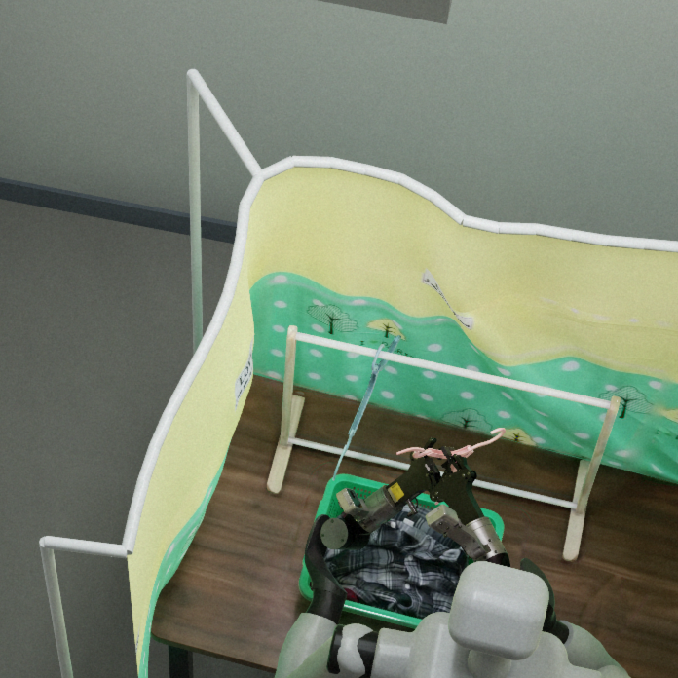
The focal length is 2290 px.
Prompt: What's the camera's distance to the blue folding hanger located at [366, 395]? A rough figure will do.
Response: 14 ft

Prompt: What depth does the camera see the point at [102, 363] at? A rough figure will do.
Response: 18 ft

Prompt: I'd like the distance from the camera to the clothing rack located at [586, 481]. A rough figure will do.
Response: 14 ft

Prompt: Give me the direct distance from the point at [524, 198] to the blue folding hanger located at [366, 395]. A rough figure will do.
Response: 4 ft

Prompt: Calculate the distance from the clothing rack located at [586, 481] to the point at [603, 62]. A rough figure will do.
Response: 3 ft

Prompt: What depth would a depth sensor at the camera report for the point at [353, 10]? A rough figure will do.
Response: 16 ft

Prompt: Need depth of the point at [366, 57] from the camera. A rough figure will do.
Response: 16 ft

